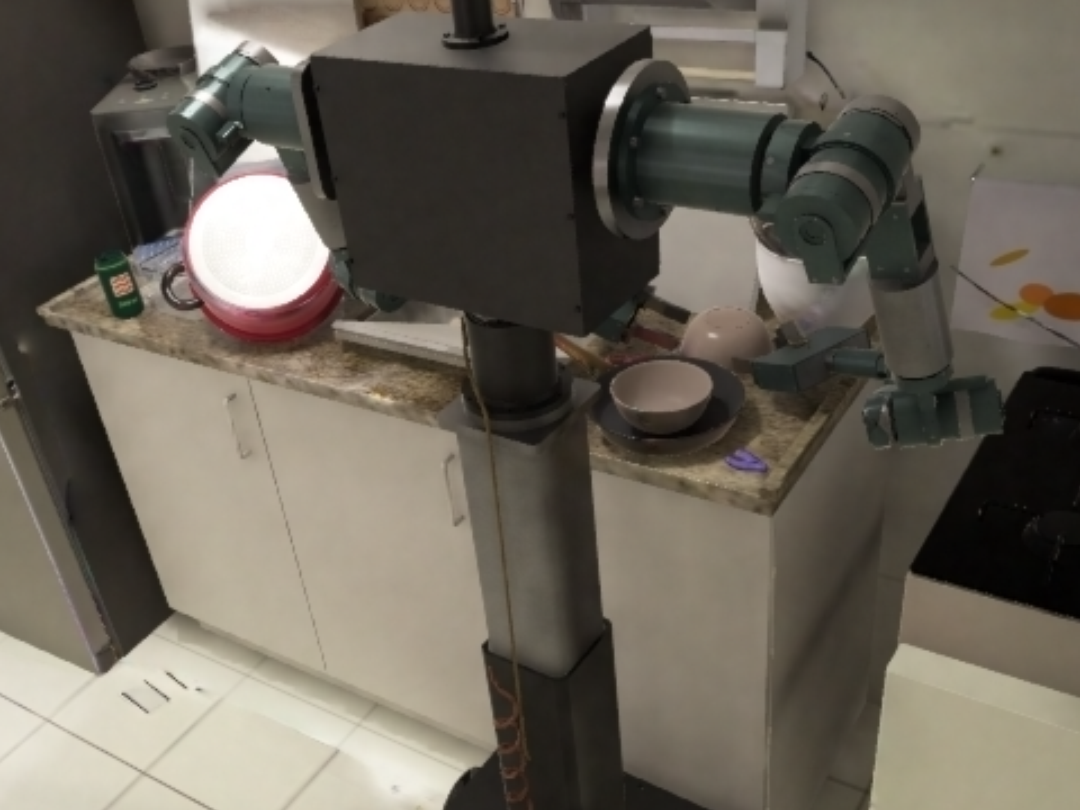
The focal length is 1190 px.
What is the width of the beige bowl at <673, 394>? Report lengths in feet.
0.5

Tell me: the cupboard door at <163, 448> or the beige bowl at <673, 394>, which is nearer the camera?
beige bowl

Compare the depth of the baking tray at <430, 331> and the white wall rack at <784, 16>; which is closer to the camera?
white wall rack

